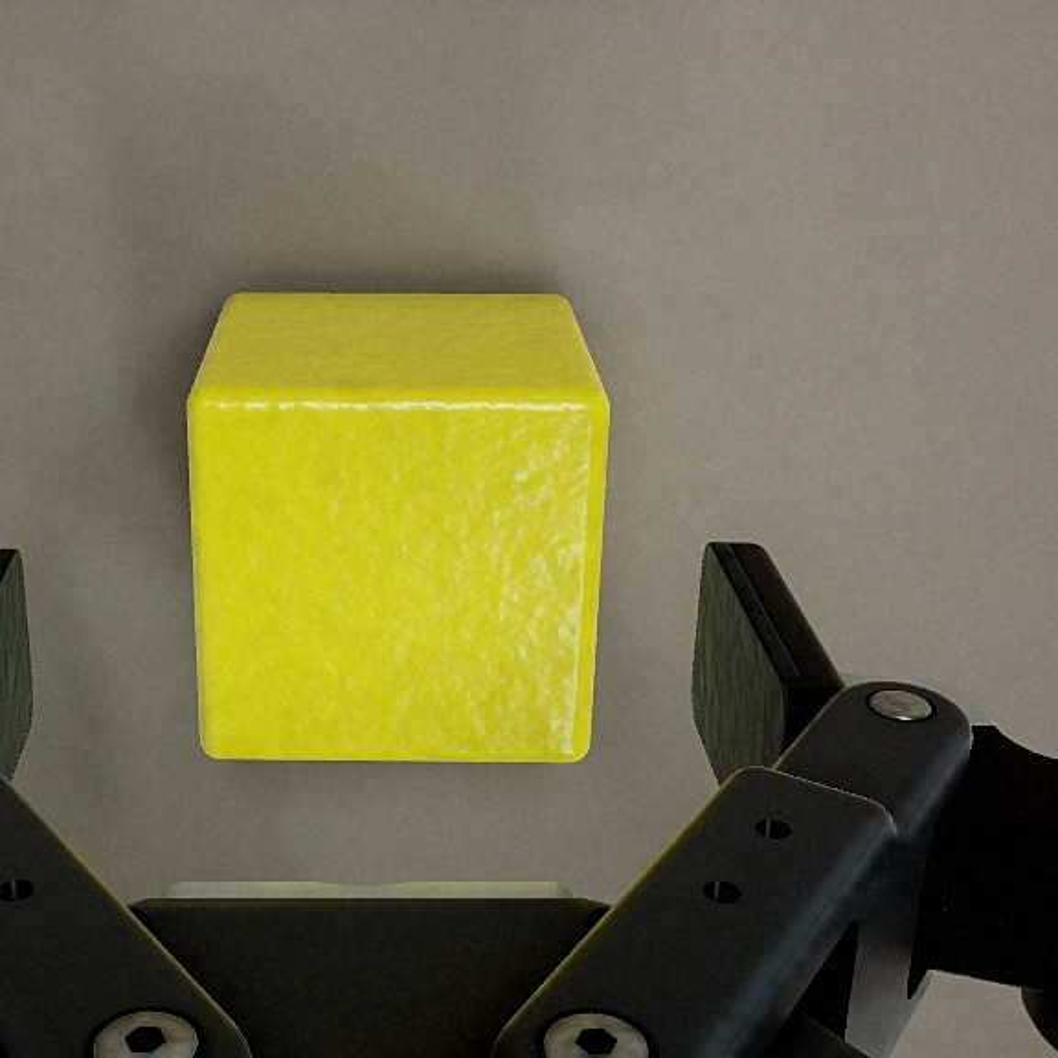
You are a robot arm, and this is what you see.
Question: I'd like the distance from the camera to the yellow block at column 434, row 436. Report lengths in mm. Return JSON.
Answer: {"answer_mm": 190}

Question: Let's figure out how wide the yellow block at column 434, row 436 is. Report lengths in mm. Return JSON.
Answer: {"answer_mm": 48}

